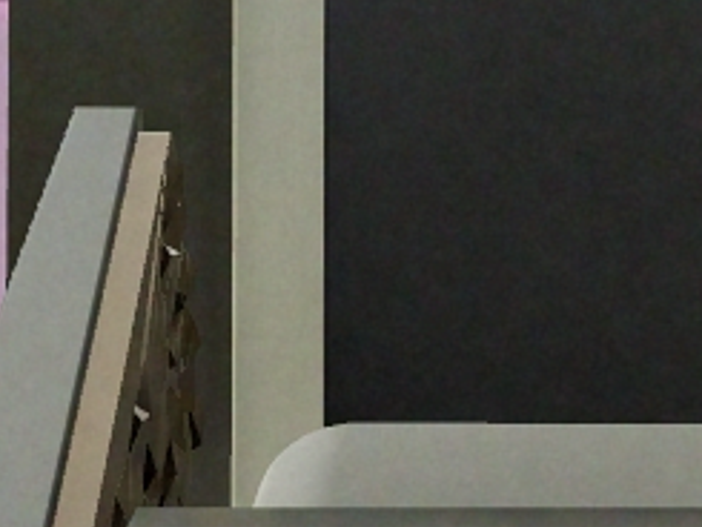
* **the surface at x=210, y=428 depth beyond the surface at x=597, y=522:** 15.3 cm
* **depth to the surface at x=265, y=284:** 21.2 cm
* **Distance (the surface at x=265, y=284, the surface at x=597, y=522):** 15.0 cm
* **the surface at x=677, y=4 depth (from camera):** 16.4 cm
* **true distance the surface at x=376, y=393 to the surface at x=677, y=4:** 3.2 cm
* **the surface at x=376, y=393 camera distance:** 17.2 cm
